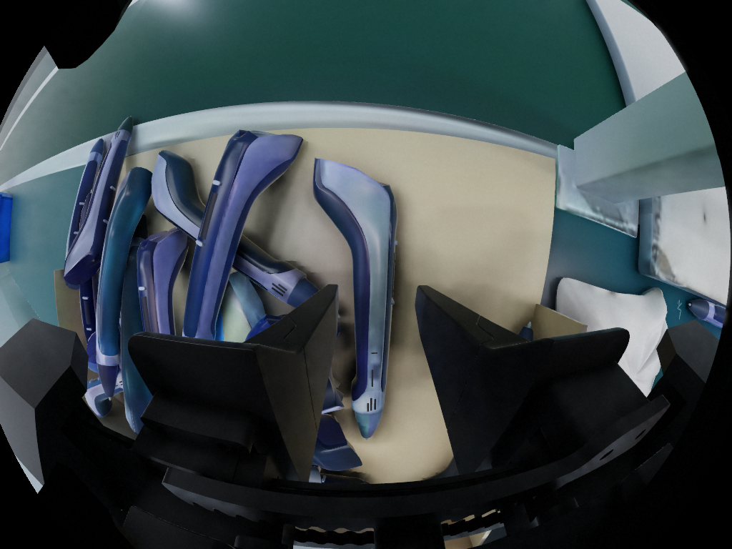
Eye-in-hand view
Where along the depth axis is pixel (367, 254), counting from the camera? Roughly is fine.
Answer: 0.14 metres
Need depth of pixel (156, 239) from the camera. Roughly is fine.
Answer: 0.15 metres
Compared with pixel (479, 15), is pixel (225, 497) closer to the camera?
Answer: yes
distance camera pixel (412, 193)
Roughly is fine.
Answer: 0.16 metres
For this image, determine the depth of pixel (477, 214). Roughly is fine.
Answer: 0.15 metres
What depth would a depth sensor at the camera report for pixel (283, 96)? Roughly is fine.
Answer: 0.17 metres
